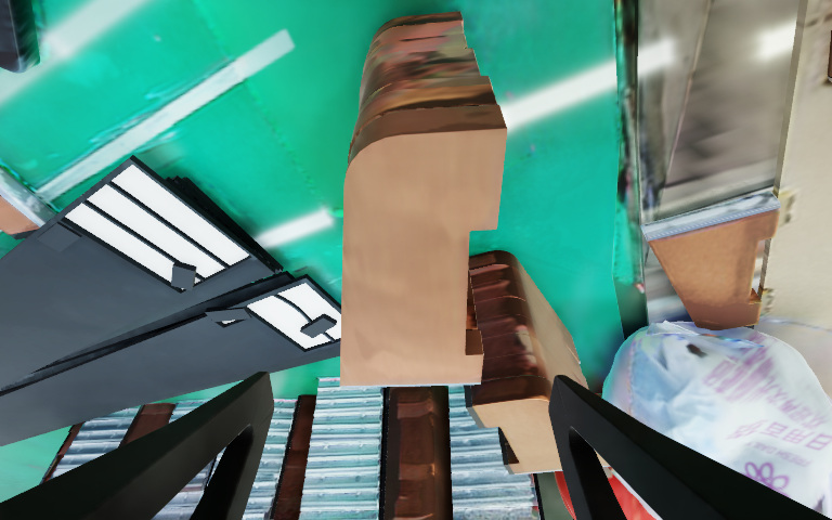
The fingertips would draw level with point (x=504, y=133) after a forward move of 2.2 cm.
Projected onto the approach axis, the distance from the fingertips to the wooden block near (x=389, y=332) comes to 6.0 cm.
To reach the wooden block near (x=389, y=332), the hand has to go left.
To reach point (x=15, y=235), the hand has to go left.
